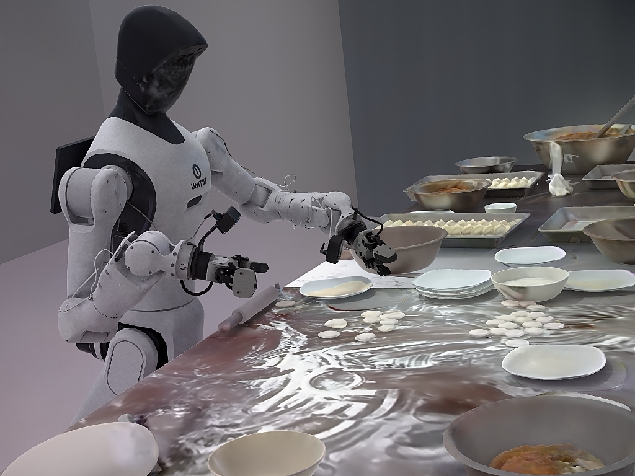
the empty white plate at pixel [552, 252] to point [604, 234] straight line (metres)	0.15
camera range to the dumpling at pixel [490, 228] (metres)	3.07
Euclidean distance the dumpling at pixel [490, 228] to the steel bowl at pixel [461, 193] (metres)	0.39
the empty white plate at pixel [552, 252] distance to camera (metres)	2.75
extra depth of the steel bowl at pixel [461, 193] over point [606, 474] (metres)	2.14
